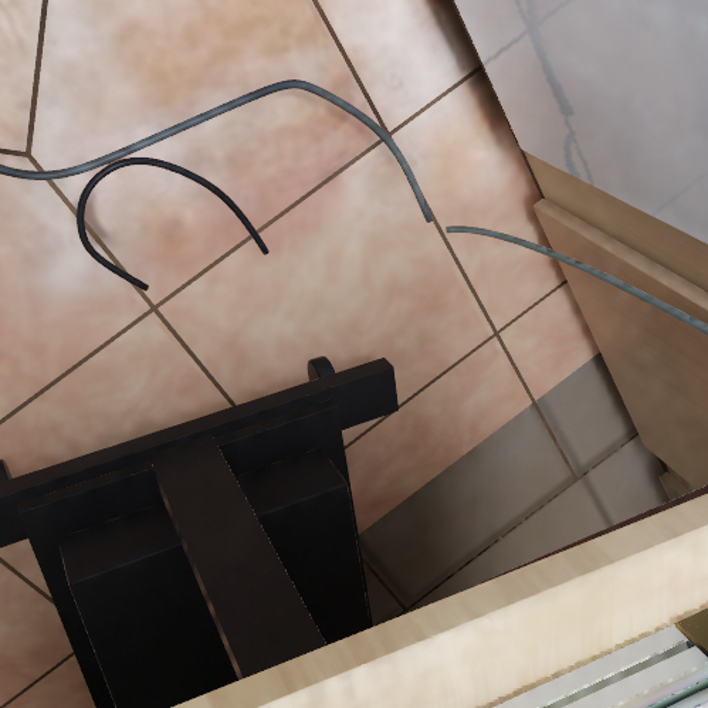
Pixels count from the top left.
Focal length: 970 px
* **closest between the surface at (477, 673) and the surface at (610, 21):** The surface at (477, 673)
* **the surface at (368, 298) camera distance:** 132.4 cm
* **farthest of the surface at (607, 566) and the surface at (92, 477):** The surface at (92, 477)
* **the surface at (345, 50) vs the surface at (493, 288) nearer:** The surface at (345, 50)
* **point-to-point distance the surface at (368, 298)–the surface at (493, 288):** 19.7 cm
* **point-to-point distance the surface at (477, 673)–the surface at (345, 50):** 80.8 cm
